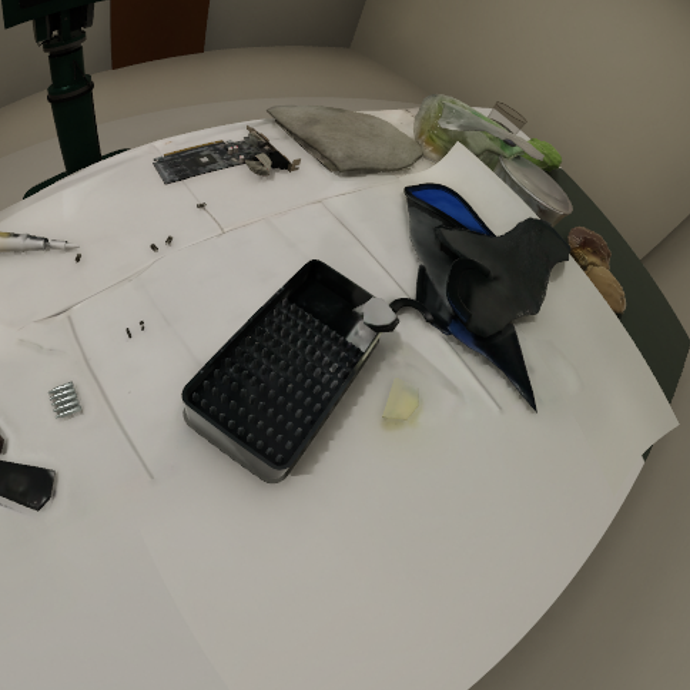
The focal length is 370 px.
Q1. How far does the black rectangular case at (238, 388) lie from the point of view of this shot?
A1. 24.9 centimetres

Q2. Find which of the graphics card board at (177, 167) and the grey towel at (337, 148) lies farther from the camera.
A2. the grey towel

Q3. which one closer to camera, the spot at (602, 275) or the spot at (553, 154)?
A3. the spot at (602, 275)

Q4. From the camera's point of view, how much farther is the spot at (62, 103) than the spot at (54, 53)?
A4. 12.2 centimetres

Q5. which is deeper the spot at (422, 113) or the spot at (548, 636)
A5. the spot at (422, 113)

Q6. The spot at (529, 645) closer than 91 centimetres to the lens? (yes/no)
A6. yes

